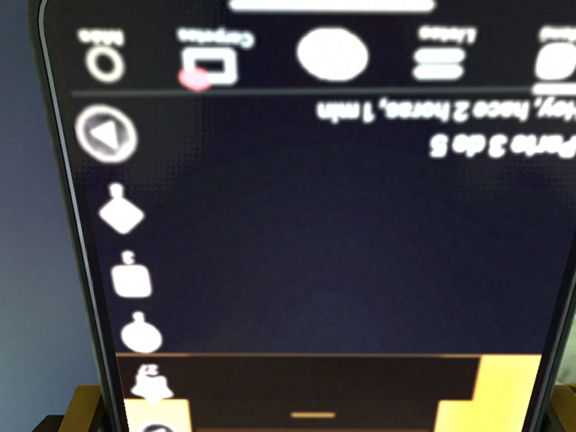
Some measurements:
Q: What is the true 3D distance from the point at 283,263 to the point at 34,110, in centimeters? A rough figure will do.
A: 10 centimeters.
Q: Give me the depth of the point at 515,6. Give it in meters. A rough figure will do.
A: 0.07 meters.
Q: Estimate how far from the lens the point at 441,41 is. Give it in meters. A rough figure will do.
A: 0.08 meters.
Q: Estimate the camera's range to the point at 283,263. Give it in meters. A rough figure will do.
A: 0.09 meters.
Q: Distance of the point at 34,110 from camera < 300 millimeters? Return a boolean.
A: True
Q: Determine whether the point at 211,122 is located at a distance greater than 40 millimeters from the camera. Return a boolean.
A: True
